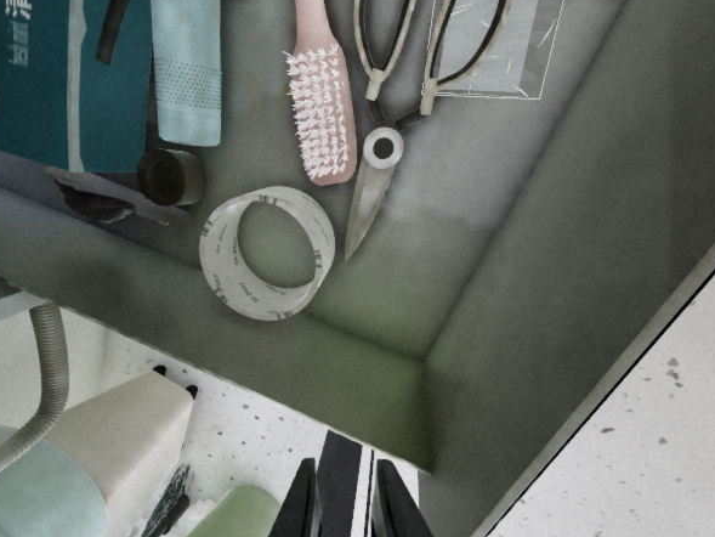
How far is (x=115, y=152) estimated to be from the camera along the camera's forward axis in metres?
0.207

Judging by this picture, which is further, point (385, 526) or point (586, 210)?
point (586, 210)

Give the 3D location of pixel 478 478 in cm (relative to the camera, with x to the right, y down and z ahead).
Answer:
(4.5, 8.0, 12.9)

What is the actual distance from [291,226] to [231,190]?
0.165 feet

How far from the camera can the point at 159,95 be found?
186 millimetres

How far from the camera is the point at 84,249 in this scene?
0.219m

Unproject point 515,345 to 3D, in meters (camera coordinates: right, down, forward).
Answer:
(0.065, 0.032, 0.143)

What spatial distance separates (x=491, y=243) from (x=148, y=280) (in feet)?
0.753

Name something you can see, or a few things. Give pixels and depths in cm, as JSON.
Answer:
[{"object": "scissors", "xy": [382, 160], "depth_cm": 19.9}, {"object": "tape roll", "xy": [215, 239], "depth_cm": 20.9}, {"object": "pink scrub brush", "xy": [318, 71], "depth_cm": 19.4}, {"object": "black cable", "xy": [107, 45], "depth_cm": 15.7}, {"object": "light blue tube", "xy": [181, 20], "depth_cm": 17.0}, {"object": "short dark cylinder", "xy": [177, 168], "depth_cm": 20.5}]

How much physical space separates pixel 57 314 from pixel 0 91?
0.333m

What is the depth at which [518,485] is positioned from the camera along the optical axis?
11.0 centimetres

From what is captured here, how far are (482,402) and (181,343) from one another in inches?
6.13

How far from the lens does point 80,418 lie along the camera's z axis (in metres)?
0.616

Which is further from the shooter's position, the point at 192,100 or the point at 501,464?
the point at 192,100

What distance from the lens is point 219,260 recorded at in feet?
0.707

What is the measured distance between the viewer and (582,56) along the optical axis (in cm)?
19.0

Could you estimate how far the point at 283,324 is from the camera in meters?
0.230

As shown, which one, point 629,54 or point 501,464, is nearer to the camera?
point 501,464
